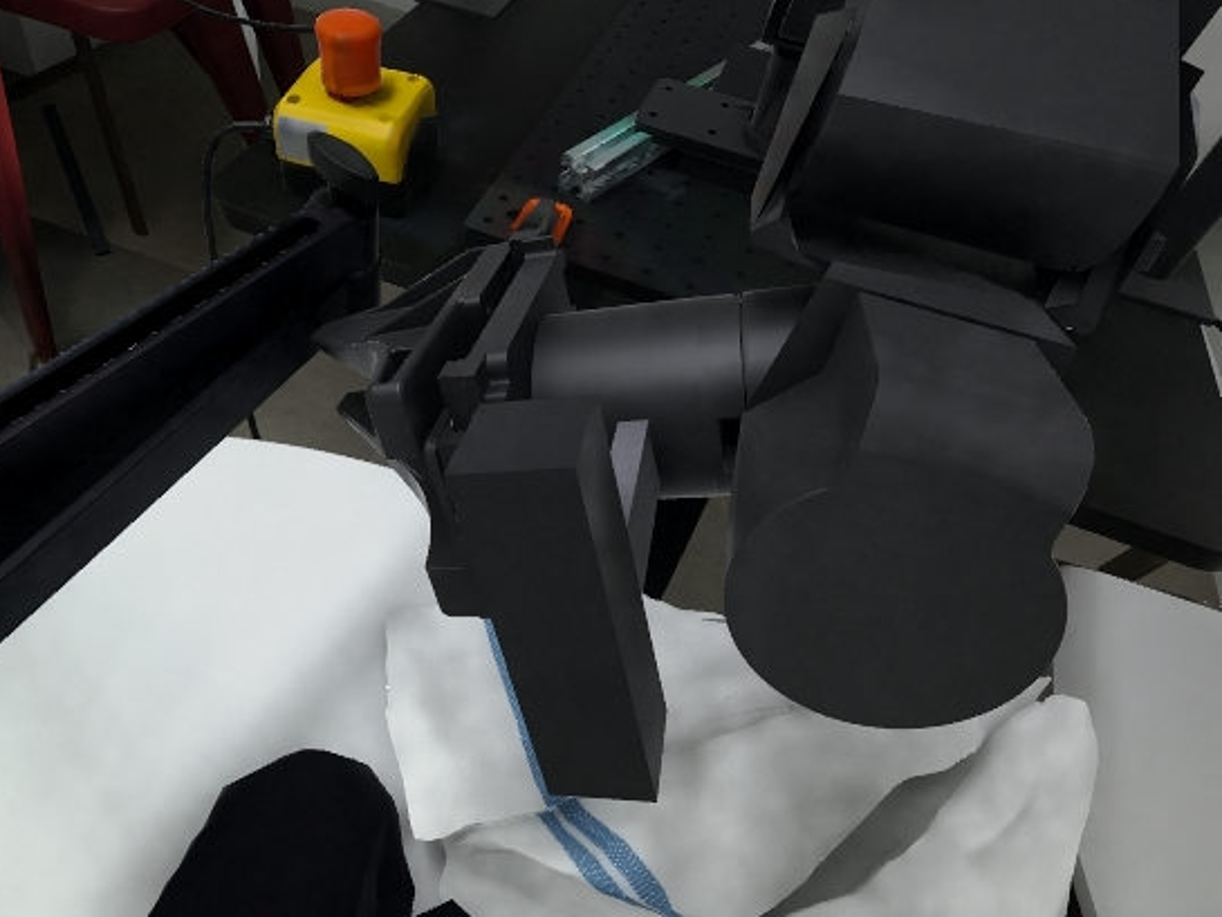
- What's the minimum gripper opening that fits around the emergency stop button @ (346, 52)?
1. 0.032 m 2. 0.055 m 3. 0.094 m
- 1.
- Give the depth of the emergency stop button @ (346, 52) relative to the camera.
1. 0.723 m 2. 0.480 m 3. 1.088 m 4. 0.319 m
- 2.
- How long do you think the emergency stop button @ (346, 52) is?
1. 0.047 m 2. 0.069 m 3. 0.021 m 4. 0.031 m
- 1.
